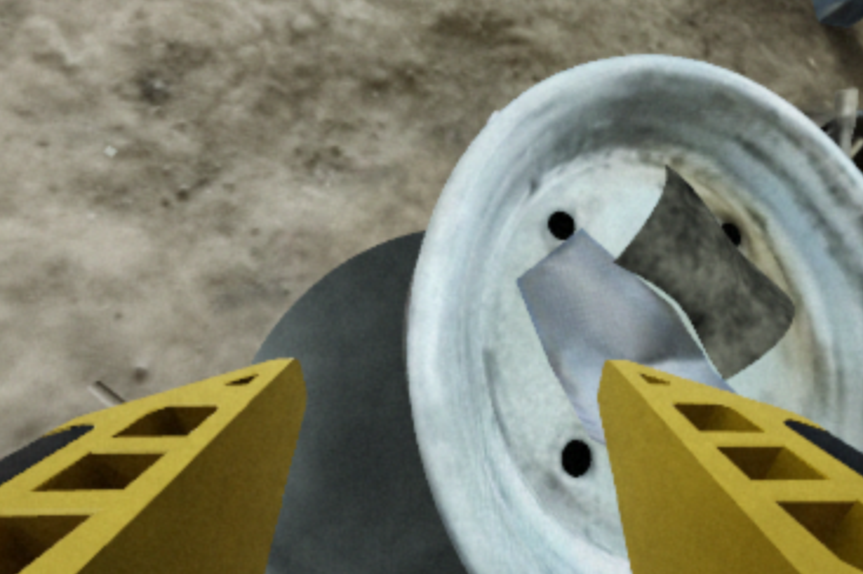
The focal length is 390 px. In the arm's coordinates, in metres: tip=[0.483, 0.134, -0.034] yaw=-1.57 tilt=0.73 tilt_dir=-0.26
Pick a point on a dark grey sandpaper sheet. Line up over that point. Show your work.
Dark grey sandpaper sheet: pixel (748, 321)
Where the gripper would land: (449, 369)
Gap right in the image ≈ 0.122 m
Gap up in the image ≈ 0.014 m
Image right, in the arm's axes = (cos(yaw), sin(yaw)) = (cos(-1.57), sin(-1.57)) = (0.001, -1.000)
Image up, in the arm's axes = (-sin(yaw), cos(yaw)) = (1.000, 0.001)
Move = gap right × image right + gap up × image up = 0.122 × (0.001, -1.000) + 0.014 × (1.000, 0.001) = (0.014, -0.122) m
Target = tip + move = (0.483, 0.134) + (0.014, -0.122) = (0.497, 0.012) m
Distance to move = √(0.014² + (-0.122)²) = 0.123 m
Lined up before the move (within 0.02 m)? 0.123 ≥ 0.02, so no
